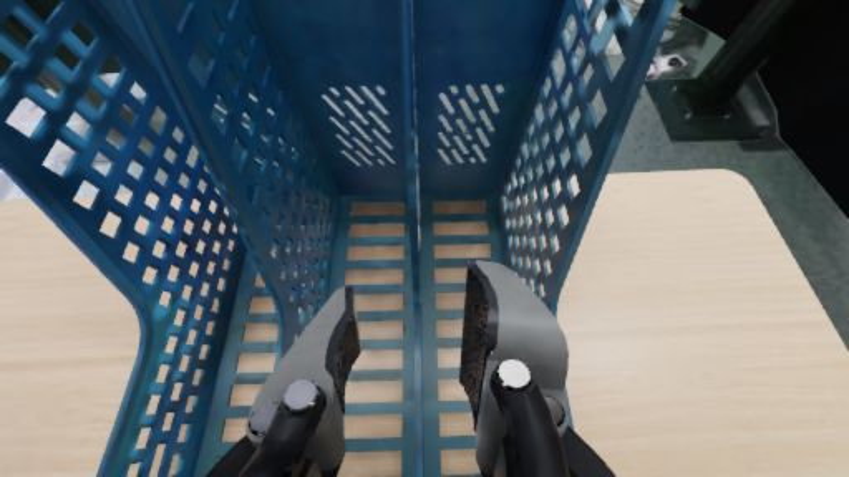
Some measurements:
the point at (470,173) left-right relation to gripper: Right.
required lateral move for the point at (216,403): Left.
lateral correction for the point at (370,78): Left.
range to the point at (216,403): 27.0 cm.
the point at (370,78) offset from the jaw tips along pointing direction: 15.3 cm.
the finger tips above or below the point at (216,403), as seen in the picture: Above.
